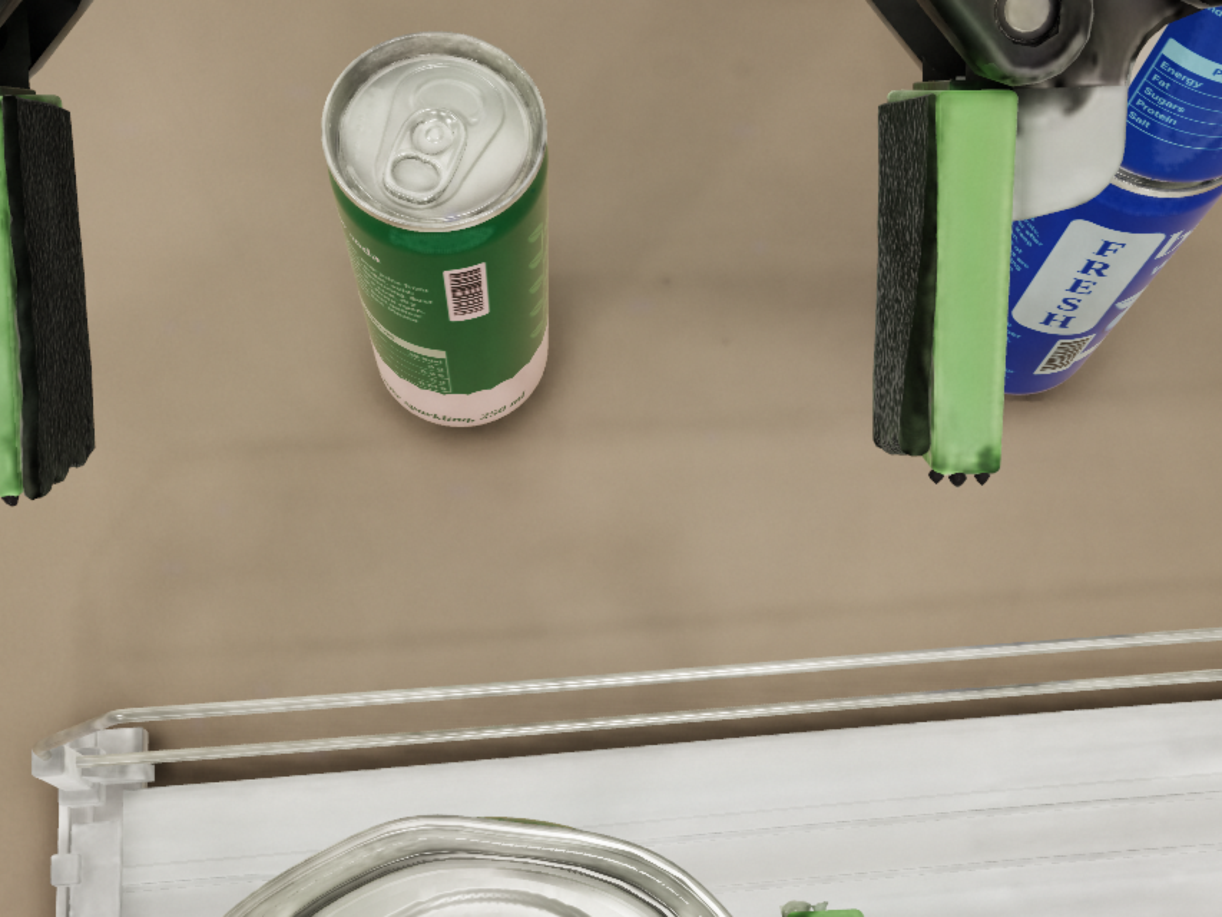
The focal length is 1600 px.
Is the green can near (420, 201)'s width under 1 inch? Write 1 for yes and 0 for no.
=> 0
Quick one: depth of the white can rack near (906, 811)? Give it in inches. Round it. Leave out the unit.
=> 17
